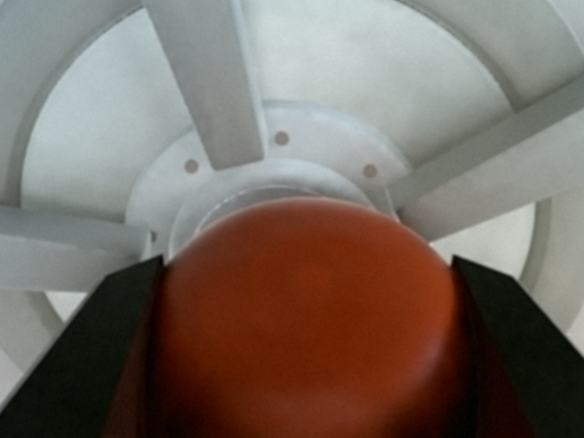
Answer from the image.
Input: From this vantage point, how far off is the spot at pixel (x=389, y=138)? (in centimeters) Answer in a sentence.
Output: The spot at pixel (x=389, y=138) has a depth from the camera of 11.2 cm.
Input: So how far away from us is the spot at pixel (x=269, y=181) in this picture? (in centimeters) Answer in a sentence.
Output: From where the picture was taken, the spot at pixel (x=269, y=181) is about 10.8 cm away.
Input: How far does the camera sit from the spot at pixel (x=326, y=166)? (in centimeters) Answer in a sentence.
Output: The camera is separated from the spot at pixel (x=326, y=166) by 11.0 cm.
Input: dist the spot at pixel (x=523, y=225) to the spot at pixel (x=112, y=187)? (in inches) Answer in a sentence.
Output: Measured in 3D, the distance from the spot at pixel (x=523, y=225) to the spot at pixel (x=112, y=187) is 3.2 in.
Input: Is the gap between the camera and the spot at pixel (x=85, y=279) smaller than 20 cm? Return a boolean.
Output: True
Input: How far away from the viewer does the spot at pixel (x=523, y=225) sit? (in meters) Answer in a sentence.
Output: Along the camera's viewing axis, the spot at pixel (x=523, y=225) is 0.123 m out.
